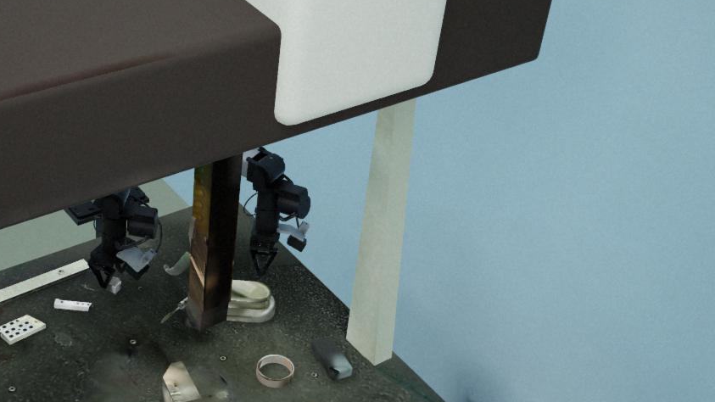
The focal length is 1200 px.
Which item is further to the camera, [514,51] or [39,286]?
[39,286]

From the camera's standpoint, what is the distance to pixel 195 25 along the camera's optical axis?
1.809 m

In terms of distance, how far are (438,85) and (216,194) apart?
558 mm

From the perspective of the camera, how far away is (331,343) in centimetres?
282.3

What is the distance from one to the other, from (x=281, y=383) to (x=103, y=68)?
1.217 metres

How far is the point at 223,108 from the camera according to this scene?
1.848 metres

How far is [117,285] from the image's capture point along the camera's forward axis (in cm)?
290.8

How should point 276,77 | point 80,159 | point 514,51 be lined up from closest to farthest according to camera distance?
point 80,159
point 276,77
point 514,51

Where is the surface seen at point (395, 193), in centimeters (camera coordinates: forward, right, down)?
(257.8, 8.2, -1.5)

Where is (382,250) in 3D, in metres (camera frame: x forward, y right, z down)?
(2.644, 0.056, 0.109)

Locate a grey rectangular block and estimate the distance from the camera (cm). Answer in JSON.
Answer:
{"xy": [335, 370], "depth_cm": 275.4}

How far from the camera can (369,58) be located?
1.950m

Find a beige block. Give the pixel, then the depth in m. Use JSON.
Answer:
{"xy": [180, 398], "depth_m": 2.577}

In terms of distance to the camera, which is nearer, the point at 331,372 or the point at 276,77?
the point at 276,77

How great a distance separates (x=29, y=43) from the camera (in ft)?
5.599

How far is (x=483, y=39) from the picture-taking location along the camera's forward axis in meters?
2.162

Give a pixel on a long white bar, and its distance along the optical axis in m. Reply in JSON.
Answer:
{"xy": [5, 295], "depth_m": 2.841}

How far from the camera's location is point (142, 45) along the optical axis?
1.741 meters

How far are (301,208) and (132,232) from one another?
1.297ft

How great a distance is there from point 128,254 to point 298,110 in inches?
41.65
